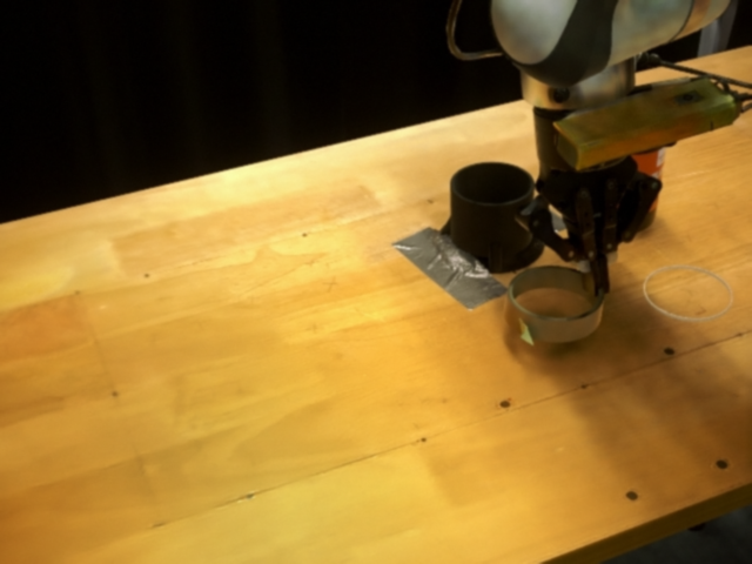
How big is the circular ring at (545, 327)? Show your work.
Physical span ~ 8.3 cm
Edges: (504, 305), (602, 305)
Span in the image = 602 - 504 = 98 px
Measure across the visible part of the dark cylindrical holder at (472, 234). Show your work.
Physical span ~ 13.8 cm
Edges: (435, 283), (532, 177)
Span in the image = sqrt((532 - 435)**2 + (283 - 177)**2) = 144 px
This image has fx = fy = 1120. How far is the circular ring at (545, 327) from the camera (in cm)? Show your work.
Distance from the camera = focal length * physical span / span in the image = 1120 * 8.3 / 98 = 94.9 cm
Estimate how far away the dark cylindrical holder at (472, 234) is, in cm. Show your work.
Distance from the camera = focal length * physical span / span in the image = 1120 * 13.8 / 144 = 107.3 cm
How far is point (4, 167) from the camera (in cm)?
140.3
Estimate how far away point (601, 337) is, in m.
0.98
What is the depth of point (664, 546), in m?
1.87
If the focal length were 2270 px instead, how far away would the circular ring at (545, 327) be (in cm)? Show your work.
Distance from the camera = focal length * physical span / span in the image = 2270 * 8.3 / 98 = 192.3 cm
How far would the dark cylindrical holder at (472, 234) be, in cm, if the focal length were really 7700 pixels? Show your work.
Distance from the camera = focal length * physical span / span in the image = 7700 * 13.8 / 144 = 737.9 cm
